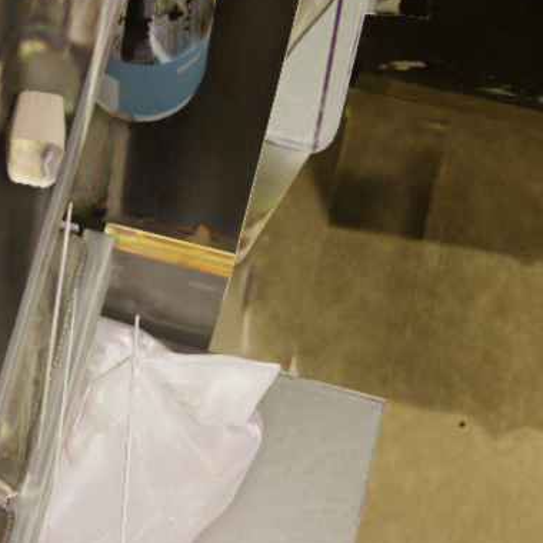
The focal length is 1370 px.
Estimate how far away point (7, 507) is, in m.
0.815
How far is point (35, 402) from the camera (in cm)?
82.9
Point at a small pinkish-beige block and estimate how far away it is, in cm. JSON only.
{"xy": [43, 113], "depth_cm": 57.9}
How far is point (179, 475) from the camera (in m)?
0.995
